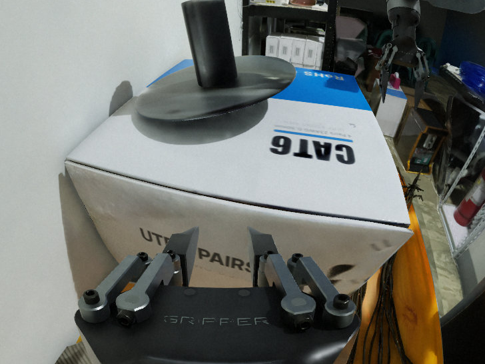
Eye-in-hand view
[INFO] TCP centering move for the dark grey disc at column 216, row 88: left 1.1 centimetres, up 12.7 centimetres
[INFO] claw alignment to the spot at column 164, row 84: left 9.8 centimetres, up 14.8 centimetres
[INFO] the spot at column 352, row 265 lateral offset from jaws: right 12.4 centimetres
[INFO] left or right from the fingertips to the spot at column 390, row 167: right
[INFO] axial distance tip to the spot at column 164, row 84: 22.0 centimetres
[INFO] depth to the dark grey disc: 32.4 centimetres
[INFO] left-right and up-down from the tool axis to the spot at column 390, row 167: right 17.7 centimetres, up 3.4 centimetres
